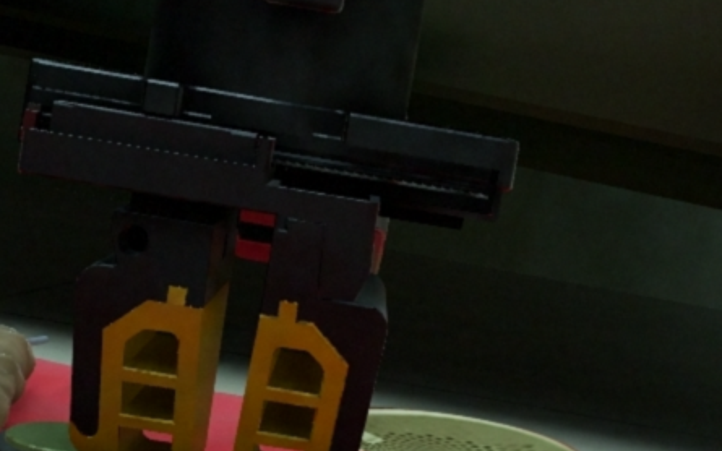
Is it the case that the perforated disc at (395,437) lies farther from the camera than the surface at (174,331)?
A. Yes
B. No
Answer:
A. Yes
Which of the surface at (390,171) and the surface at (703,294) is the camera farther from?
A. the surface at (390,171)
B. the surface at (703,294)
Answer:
B. the surface at (703,294)
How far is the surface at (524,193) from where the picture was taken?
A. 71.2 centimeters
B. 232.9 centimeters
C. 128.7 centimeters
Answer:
C. 128.7 centimeters
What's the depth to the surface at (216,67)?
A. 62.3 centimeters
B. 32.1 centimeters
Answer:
B. 32.1 centimeters
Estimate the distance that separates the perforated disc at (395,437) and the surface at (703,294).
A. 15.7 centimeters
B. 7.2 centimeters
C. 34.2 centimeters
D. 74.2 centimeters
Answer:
D. 74.2 centimeters
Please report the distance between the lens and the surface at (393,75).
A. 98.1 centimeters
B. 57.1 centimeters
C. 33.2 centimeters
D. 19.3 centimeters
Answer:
C. 33.2 centimeters
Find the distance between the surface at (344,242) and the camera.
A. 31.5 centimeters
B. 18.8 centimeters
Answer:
A. 31.5 centimeters
